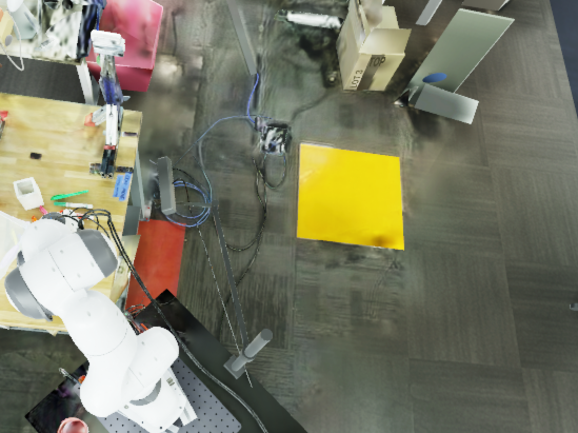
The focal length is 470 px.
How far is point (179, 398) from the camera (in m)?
1.426
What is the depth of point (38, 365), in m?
2.234
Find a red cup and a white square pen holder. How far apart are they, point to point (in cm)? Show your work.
Red cup: at (72, 429), depth ≈ 144.0 cm
White square pen holder: at (24, 192), depth ≈ 170.9 cm
Offset across the image ≈ 79.5 cm
Depth offset = 170.9 − 144.0 = 26.9 cm
Total distance = √(offset across the image² + depth offset²) = √(79.5² + 26.9²) = 83.9 cm
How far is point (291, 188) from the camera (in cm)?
272.8
